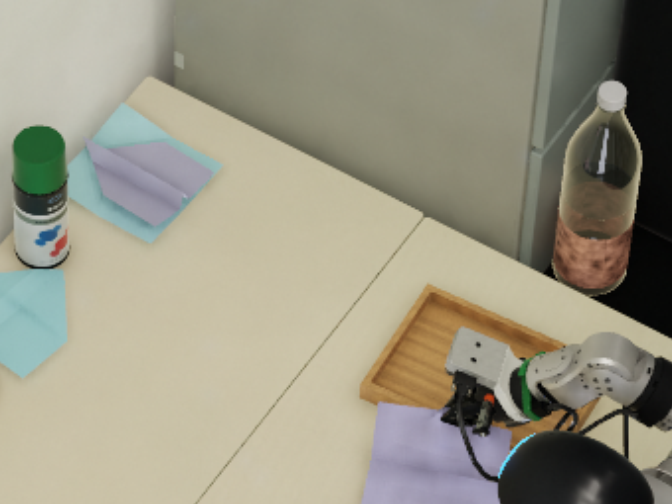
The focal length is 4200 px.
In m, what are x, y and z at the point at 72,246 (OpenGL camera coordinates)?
(-0.296, 0.007, -4.707)

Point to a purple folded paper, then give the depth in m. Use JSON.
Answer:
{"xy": [147, 186], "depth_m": 4.751}

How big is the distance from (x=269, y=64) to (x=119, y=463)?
0.512m

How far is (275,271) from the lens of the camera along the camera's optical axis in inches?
184.82

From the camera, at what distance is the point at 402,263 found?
15.444 ft

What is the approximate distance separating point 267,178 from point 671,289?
0.474 meters

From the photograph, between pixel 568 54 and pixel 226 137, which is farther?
pixel 226 137

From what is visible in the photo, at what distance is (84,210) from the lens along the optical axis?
474.0cm

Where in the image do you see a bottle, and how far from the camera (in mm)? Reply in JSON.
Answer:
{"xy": [607, 141], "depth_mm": 4554}

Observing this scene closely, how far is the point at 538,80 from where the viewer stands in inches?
176.96

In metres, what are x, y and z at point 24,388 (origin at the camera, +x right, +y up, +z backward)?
(-0.340, -0.149, -4.582)

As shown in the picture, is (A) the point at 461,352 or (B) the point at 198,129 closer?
(A) the point at 461,352

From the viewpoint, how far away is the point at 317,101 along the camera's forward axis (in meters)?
4.732

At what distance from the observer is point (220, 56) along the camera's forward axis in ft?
15.665

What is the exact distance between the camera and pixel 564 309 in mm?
4675

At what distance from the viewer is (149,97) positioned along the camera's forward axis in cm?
484.6

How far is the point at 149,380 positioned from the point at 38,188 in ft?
0.795

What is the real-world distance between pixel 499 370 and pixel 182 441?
41.0 cm
